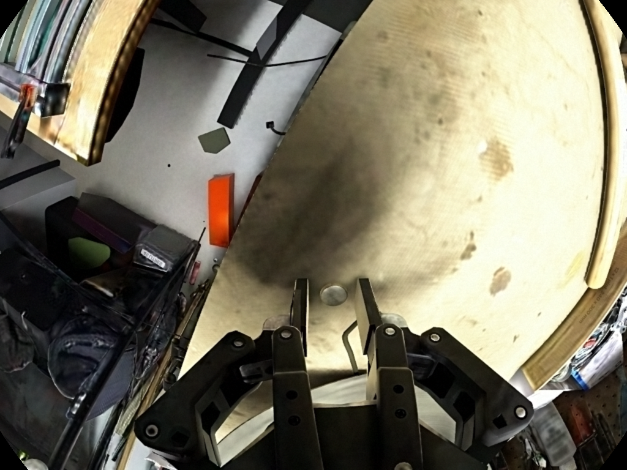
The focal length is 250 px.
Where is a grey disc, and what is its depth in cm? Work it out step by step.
Location: (332, 290)
Opposite edges: (320, 294), (347, 294)
Size in pixels = 347 - 320 = 27 px
Actual size ≈ 1.5 cm
Depth = focal length · actual size / size in pixels = 250 · 1.5 / 27 = 13.9 cm
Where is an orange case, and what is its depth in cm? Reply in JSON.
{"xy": [225, 199], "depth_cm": 98.0}
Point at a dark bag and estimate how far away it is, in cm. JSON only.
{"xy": [76, 358], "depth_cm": 42.0}
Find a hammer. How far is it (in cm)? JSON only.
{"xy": [599, 269], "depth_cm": 12.4}
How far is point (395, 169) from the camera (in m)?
0.111
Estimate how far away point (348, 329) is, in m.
0.153
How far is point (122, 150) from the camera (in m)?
0.932
